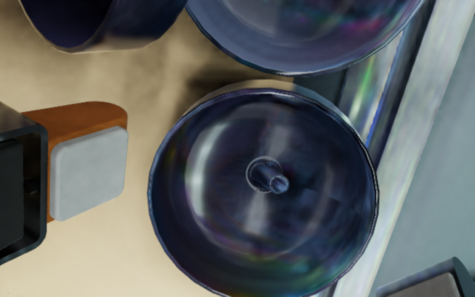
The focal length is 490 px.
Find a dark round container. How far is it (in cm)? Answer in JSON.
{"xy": [312, 197], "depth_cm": 18.5}
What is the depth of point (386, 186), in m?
0.195
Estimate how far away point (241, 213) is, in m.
0.190
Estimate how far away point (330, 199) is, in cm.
18.2
